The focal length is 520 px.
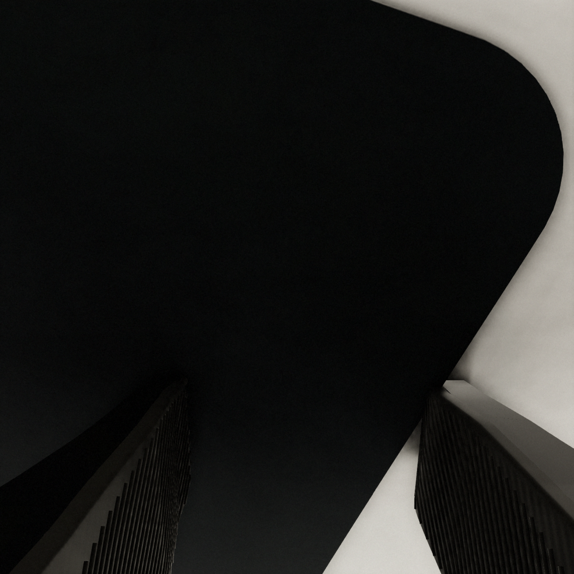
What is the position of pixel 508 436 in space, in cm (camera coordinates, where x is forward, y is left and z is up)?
(6.3, -2.7, -1.8)

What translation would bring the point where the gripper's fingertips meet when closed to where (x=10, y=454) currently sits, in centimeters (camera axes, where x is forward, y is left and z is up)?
(1.4, 5.9, -0.8)

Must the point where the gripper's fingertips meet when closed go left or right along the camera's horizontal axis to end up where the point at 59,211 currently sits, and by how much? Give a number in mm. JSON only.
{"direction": "left", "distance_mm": 36}

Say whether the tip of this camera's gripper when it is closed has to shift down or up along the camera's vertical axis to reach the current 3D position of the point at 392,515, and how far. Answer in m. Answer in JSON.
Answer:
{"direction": "down", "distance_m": 0.020}

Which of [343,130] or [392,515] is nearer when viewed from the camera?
[343,130]

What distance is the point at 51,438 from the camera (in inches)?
3.96

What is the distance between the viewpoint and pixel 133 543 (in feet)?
0.200

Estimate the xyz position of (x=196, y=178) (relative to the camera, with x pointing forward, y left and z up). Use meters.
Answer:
(0.070, 0.012, 0.015)

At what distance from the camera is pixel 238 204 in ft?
0.232

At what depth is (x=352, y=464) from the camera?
0.094m

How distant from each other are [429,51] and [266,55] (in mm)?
19

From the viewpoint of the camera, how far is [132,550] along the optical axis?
6.1cm

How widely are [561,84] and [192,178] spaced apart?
4.7 centimetres

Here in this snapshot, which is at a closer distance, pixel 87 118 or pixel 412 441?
pixel 87 118

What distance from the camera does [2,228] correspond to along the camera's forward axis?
0.077 meters

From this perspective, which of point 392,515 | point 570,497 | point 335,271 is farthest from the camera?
point 392,515

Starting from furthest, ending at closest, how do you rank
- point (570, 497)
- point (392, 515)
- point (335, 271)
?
1. point (392, 515)
2. point (335, 271)
3. point (570, 497)

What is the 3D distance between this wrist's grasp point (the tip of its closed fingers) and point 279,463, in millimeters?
10

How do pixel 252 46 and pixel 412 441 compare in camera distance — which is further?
pixel 412 441

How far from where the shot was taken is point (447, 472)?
0.075m

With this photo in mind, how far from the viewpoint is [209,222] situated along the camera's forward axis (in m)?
0.073

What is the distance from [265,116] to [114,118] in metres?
0.020

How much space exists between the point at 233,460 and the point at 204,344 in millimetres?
27

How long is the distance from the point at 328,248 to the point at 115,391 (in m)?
0.048

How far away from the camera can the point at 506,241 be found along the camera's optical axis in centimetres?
6.9

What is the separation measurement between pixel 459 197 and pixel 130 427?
0.052 metres

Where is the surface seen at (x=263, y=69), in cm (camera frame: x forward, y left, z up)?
(6.2, 0.3, 2.6)
